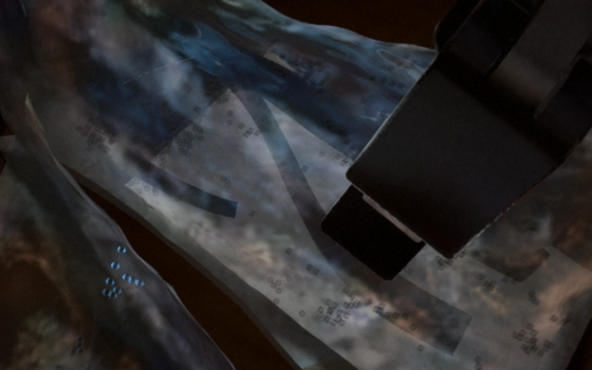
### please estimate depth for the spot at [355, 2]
Approx. 17.9 inches.

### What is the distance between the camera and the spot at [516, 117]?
Approx. 8.0 inches.

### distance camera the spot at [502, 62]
Approx. 8.1 inches.

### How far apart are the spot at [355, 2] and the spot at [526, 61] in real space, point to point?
Approx. 9.9 inches.

